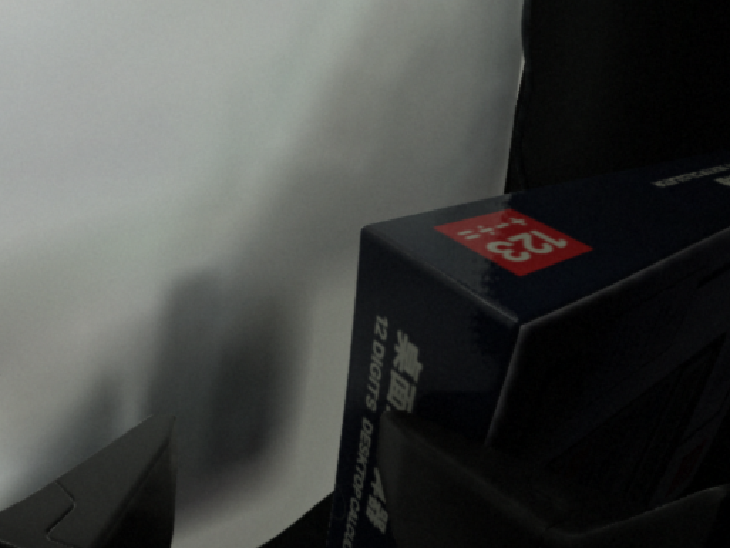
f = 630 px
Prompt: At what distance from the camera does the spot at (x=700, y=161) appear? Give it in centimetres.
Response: Roughly 18.7 centimeters

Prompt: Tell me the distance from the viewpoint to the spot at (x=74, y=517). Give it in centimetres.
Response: Roughly 5.7 centimeters

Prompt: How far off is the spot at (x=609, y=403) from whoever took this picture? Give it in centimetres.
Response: Roughly 13.2 centimeters

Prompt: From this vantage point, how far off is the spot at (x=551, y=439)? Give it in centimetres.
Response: Roughly 11.7 centimeters

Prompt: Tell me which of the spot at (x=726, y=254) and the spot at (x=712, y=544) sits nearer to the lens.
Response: The spot at (x=712, y=544)

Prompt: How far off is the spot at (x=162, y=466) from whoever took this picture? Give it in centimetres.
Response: Roughly 8.2 centimeters

